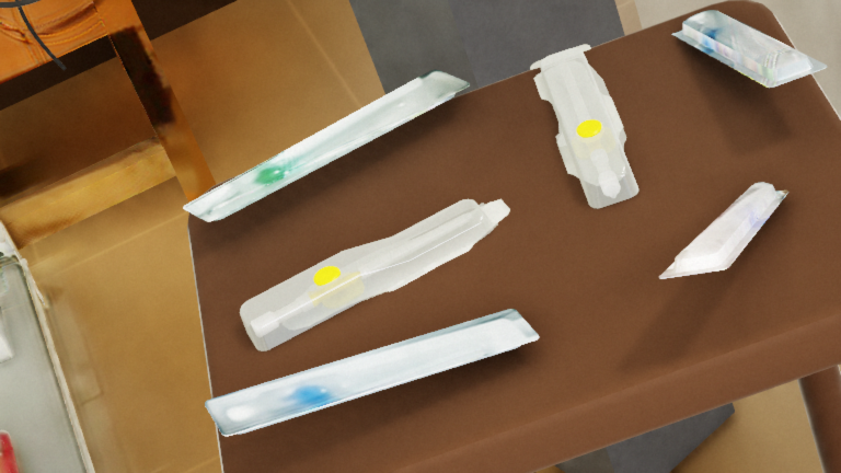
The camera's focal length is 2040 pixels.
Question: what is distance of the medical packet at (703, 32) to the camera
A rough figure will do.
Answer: Roughly 94 cm from the viewpoint.

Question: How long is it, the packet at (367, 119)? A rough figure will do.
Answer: I'd put the packet at (367, 119) at 14 cm.

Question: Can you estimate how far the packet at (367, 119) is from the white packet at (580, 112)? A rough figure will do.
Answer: Looks like 10 cm.

